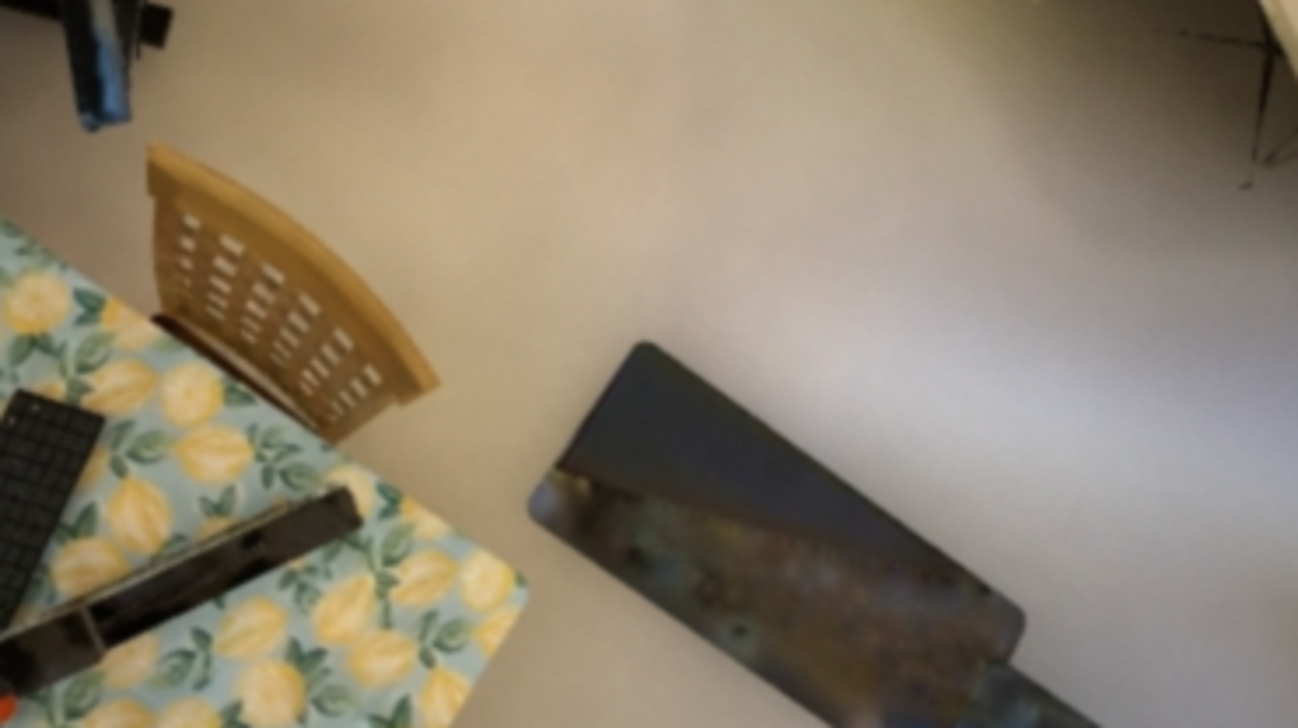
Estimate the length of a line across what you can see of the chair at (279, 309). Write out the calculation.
Real size ≈ 40.3 cm
Opposite edges: (154, 222), (412, 402)
Apparent size = √((412 − 154)² + (402 − 222)²) = 315 px
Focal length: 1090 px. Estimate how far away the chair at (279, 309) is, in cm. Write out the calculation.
Distance = focal length × real size ÷ apparent size = 1090 × 40.3 ÷ 315 = 139.5 cm
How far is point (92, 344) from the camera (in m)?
1.368
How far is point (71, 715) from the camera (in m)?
1.270
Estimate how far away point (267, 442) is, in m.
1.400
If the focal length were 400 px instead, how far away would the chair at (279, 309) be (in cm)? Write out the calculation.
Distance = focal length × real size ÷ apparent size = 400 × 40.3 ÷ 315 = 51.2 cm
